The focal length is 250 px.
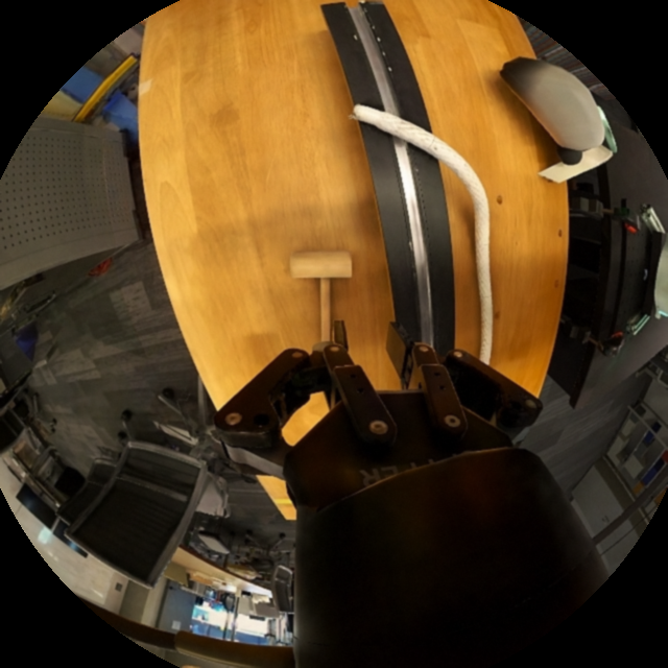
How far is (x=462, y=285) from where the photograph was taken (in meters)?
0.291

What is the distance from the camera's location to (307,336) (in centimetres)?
31.9

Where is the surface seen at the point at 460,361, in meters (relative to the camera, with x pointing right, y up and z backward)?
(0.064, -0.014, -0.116)

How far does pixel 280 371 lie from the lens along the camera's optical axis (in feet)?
0.342

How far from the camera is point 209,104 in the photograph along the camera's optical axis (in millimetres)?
187

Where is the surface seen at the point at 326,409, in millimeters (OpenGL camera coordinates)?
(-12, -114, -371)

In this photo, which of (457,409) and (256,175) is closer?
(457,409)

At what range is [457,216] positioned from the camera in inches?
10.02

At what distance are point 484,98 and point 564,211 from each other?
201 mm

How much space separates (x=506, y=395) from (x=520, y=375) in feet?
1.214

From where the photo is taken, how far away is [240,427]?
74 mm

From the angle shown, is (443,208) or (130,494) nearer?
(443,208)

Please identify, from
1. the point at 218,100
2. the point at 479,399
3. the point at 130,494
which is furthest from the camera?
the point at 130,494

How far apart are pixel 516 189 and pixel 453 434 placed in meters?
0.340

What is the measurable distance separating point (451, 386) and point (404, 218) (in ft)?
0.559

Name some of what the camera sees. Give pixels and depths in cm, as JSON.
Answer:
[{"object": "chair", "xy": [145, 486], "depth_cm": 72.9}, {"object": "wooden mallet", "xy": [299, 262], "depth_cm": 24.9}, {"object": "white rope", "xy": [484, 286], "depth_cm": 27.6}]

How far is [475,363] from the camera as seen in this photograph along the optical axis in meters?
0.113

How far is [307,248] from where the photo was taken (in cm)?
27.2
